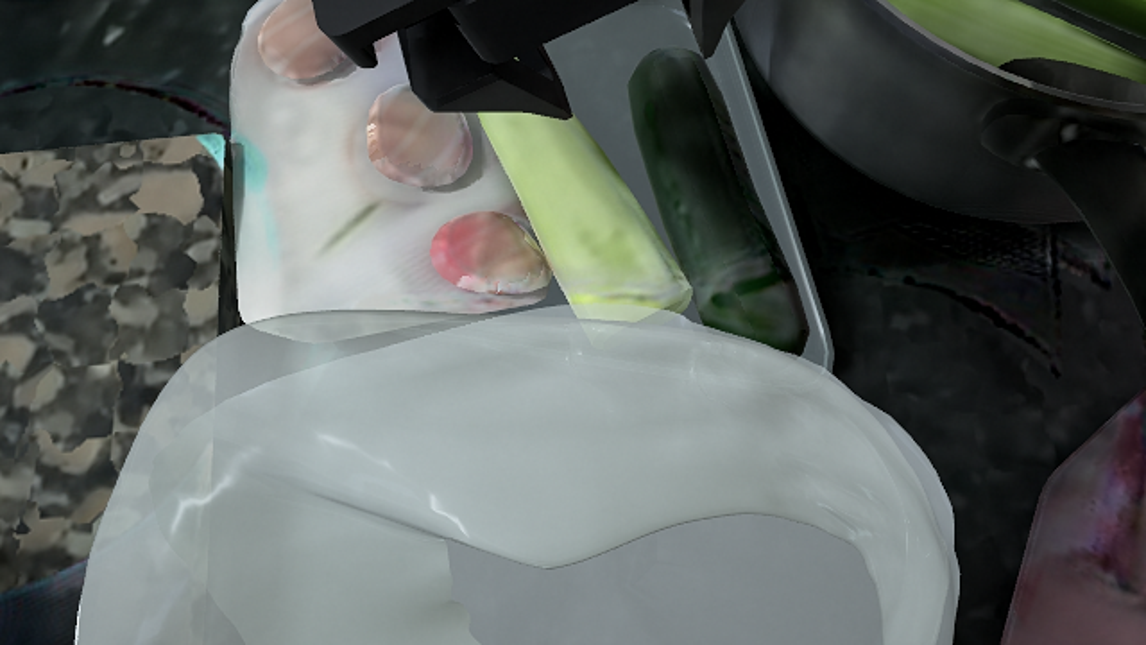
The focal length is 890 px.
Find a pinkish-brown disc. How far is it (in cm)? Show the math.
Pixel: (427, 138)
Edge pixels: (369, 113), (465, 170)
Size in pixels = sqrt((465 - 369)**2 + (170 - 113)**2) = 112 px
True size ~ 4.1 cm
Depth = focal length * true size / size in pixels = 890 * 4.1 / 112 = 32.6 cm
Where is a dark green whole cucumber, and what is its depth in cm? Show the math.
Pixel: (693, 147)
Edge pixels: (664, 227), (755, 191)
Size in pixels = sqrt((755 - 664)**2 + (227 - 191)**2) = 98 px
True size ~ 3.3 cm
Depth = focal length * true size / size in pixels = 890 * 3.3 / 98 = 30.0 cm
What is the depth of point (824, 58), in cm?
28.9
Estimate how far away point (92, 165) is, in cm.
31.0
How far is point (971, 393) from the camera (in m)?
0.307
